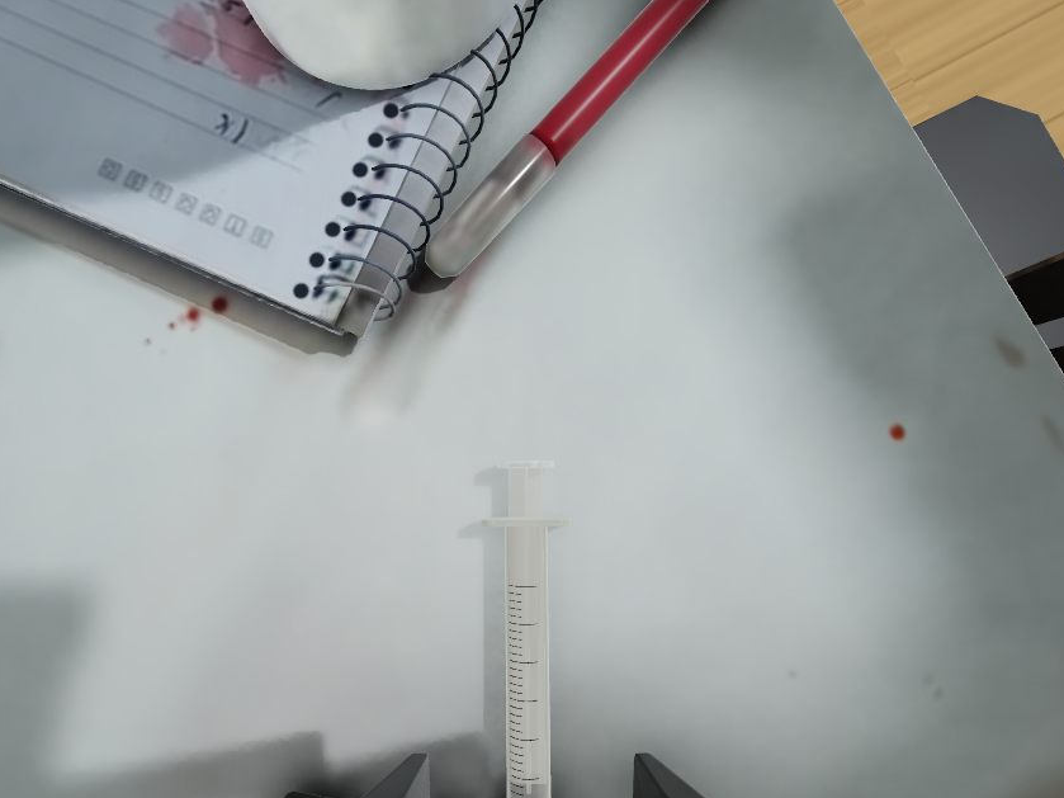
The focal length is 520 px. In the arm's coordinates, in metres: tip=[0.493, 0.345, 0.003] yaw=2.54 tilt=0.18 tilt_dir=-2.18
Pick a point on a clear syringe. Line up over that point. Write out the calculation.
Clear syringe: pixel (526, 544)
Going straight down, the gripper lands at: (529, 714)
Error right in the picture ≈ -0.001 m
Error up in the picture ≈ 0.038 m
Picture right, in the arm's axes = (cos(yaw), sin(yaw)) = (cos(2.54), sin(2.54)) = (-0.824, 0.566)
Picture up, in the arm's axes = (-sin(yaw), cos(yaw)) = (-0.566, -0.824)
Move = error right × picture right + error up × picture up = -0.001 × (-0.824, 0.566) + 0.038 × (-0.566, -0.824) = (-0.021, -0.032) m
Target = tip + move = (0.493, 0.345) + (-0.021, -0.032) = (0.472, 0.313) m
Distance to move = √((-0.021)² + (-0.032)²) = 0.038 m
Lined up before the move (within 0.02 m)? 0.038 ≥ 0.02, so no
